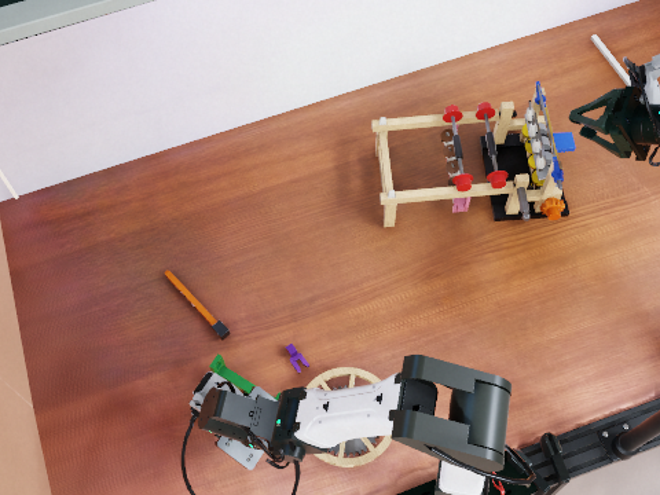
Q: distance from camera to point (635, 277) (metres)? Number only.
A: 1.42
Q: i need the depth for the blue bracket at (558, 143)
Answer in metres. Number only.
A: 1.40
Q: What's the as-the-crow-flies distance from the blue bracket at (558, 143) to the rail at (400, 195) (metres)? Number only.
A: 0.27
Q: I want to know how far the rail at (400, 195) is from the camera. Answer in metres. Number only.
A: 1.38
Q: I'd like the distance from the camera to the wheelset at (451, 117). Answer in metres. Number only.
A: 1.44
